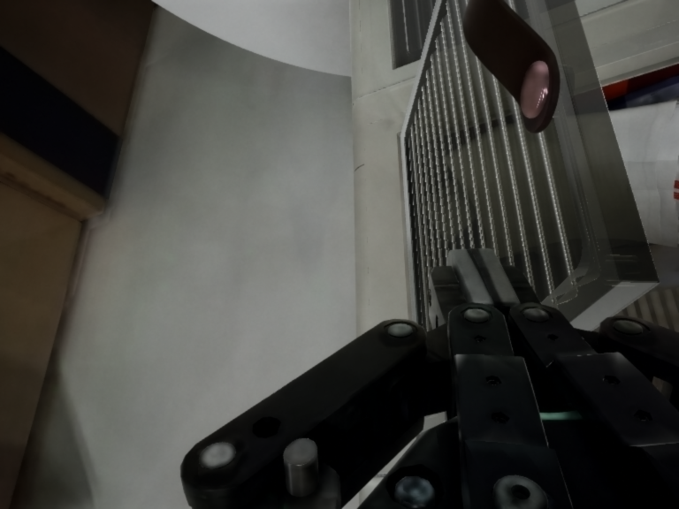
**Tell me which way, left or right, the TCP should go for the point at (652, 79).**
right

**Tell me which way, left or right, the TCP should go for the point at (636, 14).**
right

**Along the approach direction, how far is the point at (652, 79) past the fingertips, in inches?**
9.0 inches

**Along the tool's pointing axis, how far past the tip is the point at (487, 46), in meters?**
0.028 meters

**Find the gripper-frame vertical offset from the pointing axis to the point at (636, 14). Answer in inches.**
up by 3.1 inches

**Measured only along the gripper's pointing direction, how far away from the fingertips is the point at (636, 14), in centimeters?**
20.8 centimeters

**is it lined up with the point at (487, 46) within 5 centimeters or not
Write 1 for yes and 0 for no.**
0

